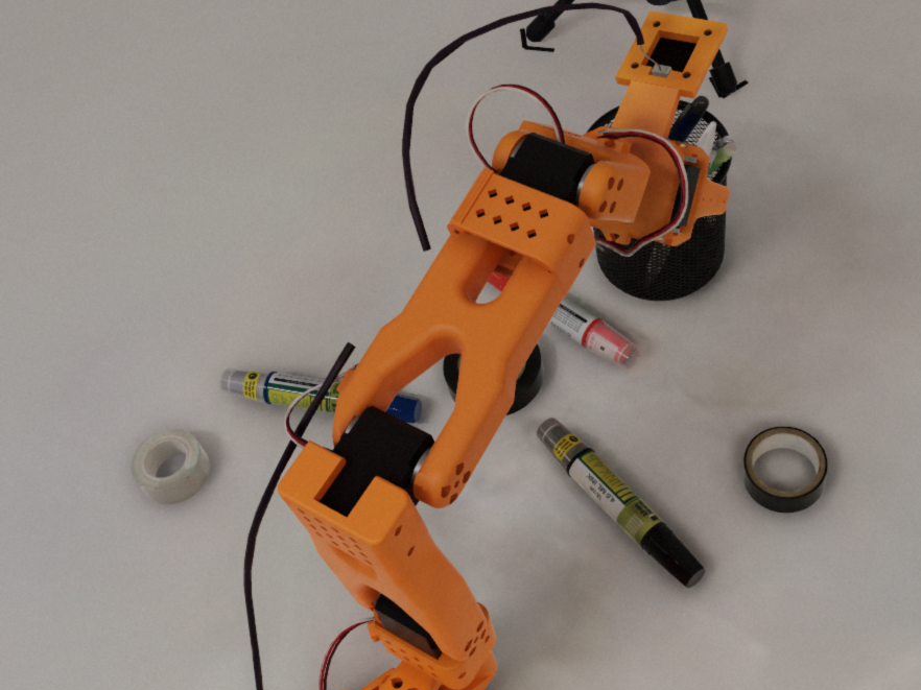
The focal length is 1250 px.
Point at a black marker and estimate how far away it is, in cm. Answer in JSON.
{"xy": [637, 509], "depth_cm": 70.4}
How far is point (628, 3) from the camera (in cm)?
98.7
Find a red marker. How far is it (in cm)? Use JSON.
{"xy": [572, 325], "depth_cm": 78.7}
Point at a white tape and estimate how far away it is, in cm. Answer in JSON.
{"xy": [155, 491], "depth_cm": 74.9}
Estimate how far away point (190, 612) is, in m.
0.720
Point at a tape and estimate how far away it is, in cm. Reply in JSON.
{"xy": [784, 438], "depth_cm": 73.0}
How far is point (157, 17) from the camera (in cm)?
104.2
